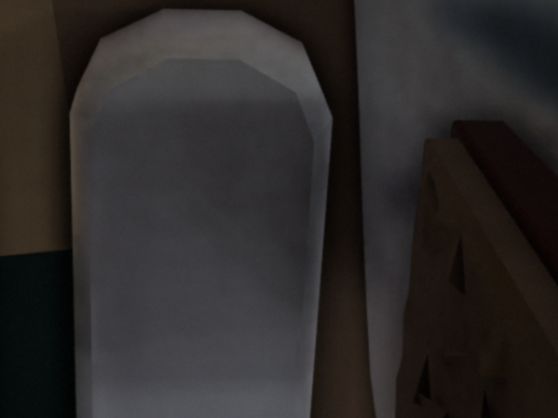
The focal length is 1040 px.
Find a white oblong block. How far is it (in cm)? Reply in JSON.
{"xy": [224, 363], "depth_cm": 8.1}
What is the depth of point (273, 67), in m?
0.073
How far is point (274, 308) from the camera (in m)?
0.079
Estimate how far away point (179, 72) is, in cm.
7.2
